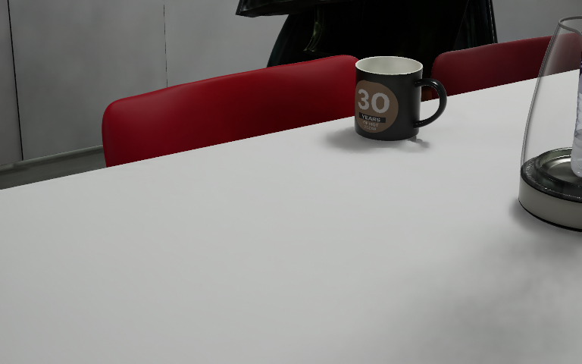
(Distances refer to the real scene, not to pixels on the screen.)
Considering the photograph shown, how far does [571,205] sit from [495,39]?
1.115 metres

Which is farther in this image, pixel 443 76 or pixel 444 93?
pixel 443 76

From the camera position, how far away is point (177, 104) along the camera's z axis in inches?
61.31

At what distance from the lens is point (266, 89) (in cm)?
165.9

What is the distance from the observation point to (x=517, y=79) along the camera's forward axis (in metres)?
1.847

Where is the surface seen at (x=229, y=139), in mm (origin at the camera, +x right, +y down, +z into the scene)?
(-92, -63, 1647)

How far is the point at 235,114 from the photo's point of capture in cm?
164.6

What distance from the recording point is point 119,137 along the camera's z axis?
4.837 feet

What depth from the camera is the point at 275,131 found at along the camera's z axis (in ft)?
5.488

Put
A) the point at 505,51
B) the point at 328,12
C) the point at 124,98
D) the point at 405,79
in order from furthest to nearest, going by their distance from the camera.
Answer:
1. the point at 328,12
2. the point at 505,51
3. the point at 124,98
4. the point at 405,79

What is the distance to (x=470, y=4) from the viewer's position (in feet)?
7.089

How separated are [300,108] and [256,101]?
0.224 feet

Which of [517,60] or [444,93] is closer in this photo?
[444,93]

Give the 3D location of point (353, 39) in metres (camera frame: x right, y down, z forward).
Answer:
(0.119, -0.272, 2.104)

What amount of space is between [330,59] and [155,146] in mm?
345

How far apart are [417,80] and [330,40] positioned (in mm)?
692

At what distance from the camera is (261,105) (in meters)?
1.659
